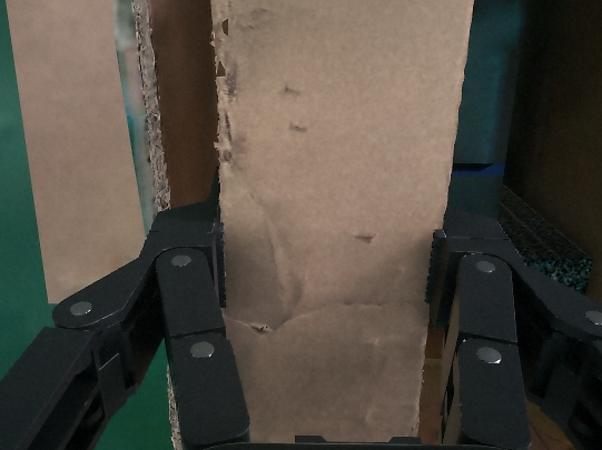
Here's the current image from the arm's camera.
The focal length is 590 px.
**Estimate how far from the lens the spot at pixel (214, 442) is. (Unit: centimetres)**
The spot at pixel (214, 442) lies at roughly 8.1 cm from the camera.

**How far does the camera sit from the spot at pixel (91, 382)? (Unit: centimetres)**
The spot at pixel (91, 382) has a depth from the camera of 10.2 cm.

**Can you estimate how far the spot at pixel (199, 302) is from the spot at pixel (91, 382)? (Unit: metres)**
The distance of the spot at pixel (91, 382) from the spot at pixel (199, 302) is about 0.023 m.

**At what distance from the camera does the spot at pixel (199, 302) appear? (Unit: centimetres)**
The camera sees the spot at pixel (199, 302) at a depth of 10.6 cm.

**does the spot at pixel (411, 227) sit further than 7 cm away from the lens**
yes

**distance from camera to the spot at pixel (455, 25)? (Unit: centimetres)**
The distance between the lens and the spot at pixel (455, 25) is 11.6 cm.

